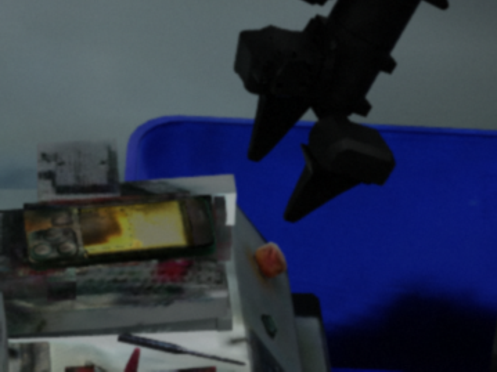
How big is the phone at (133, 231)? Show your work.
True size: about 15.7 cm
Opposite edges: (26, 241), (213, 224)
Apparent size = sqrt((213 - 26)^2 + (241 - 224)^2) = 188 px
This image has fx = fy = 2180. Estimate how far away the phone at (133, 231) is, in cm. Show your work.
Distance = focal length * true size / apparent size = 2180 * 15.7 / 188 = 182.1 cm
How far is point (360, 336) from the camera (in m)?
2.662
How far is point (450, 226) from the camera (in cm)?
257.4
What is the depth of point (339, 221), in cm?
256.7
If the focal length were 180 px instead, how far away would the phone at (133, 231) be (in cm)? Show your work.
Distance = focal length * true size / apparent size = 180 * 15.7 / 188 = 15.0 cm
